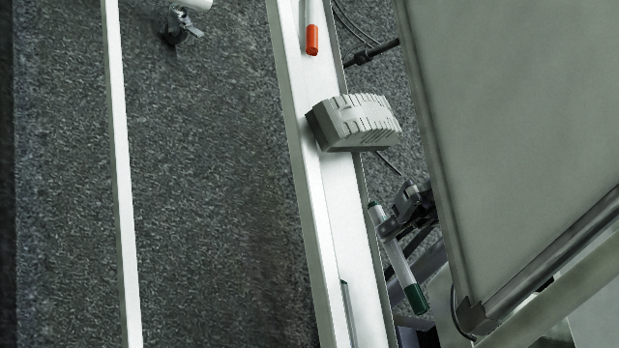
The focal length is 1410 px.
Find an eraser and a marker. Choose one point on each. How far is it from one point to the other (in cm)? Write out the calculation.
Eraser: at (345, 130), depth ≈ 169.9 cm
Marker: at (402, 267), depth ≈ 161.3 cm
Gap in the image plane ≈ 17.1 cm
Depth gap = 169.9 − 161.3 = 8.6 cm
Straight-line distance = √(gap in the image plane² + depth gap²) = √(17.1² + 8.6²) = 19.1 cm
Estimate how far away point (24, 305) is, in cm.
220.6
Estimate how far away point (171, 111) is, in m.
2.63
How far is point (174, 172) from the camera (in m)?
2.55
